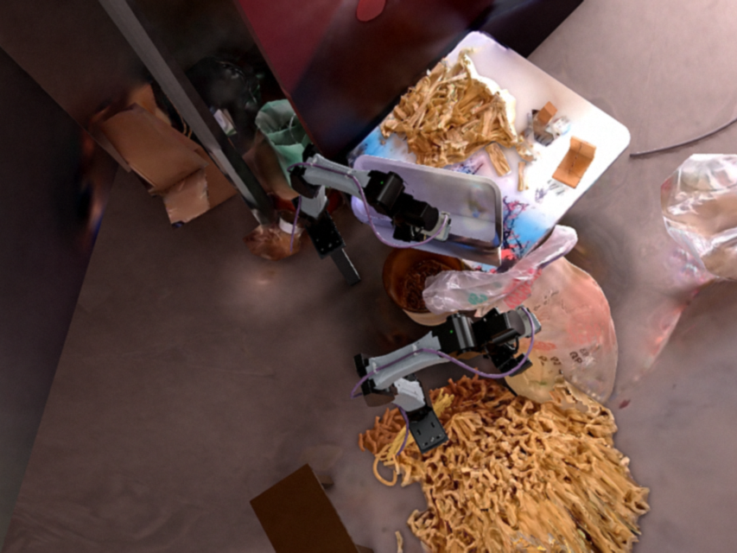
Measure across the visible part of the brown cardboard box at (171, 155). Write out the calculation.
True span ≈ 21.2 cm
Edges: (139, 179), (193, 140)
Apparent span = √((193 − 139)² + (179 − 140)²) = 67 px
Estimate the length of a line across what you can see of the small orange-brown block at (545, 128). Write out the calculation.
True span ≈ 10.8 cm
Edges: (544, 106), (547, 145)
Apparent span = √((547 − 544)² + (145 − 106)²) = 39 px
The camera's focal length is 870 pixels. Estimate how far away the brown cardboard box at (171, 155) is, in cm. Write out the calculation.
Distance from the camera = focal length × true span ÷ apparent span = 870 × 21.2 ÷ 67 = 275.3 cm
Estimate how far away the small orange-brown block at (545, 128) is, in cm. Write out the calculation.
Distance from the camera = focal length × true span ÷ apparent span = 870 × 10.8 ÷ 39 = 240.9 cm
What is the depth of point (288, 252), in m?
2.955
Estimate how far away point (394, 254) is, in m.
2.733
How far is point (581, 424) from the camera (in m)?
2.625
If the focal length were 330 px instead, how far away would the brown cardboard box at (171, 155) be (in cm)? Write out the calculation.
Distance from the camera = focal length × true span ÷ apparent span = 330 × 21.2 ÷ 67 = 104.4 cm
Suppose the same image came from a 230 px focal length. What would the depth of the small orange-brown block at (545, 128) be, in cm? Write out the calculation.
Distance from the camera = focal length × true span ÷ apparent span = 230 × 10.8 ÷ 39 = 63.7 cm
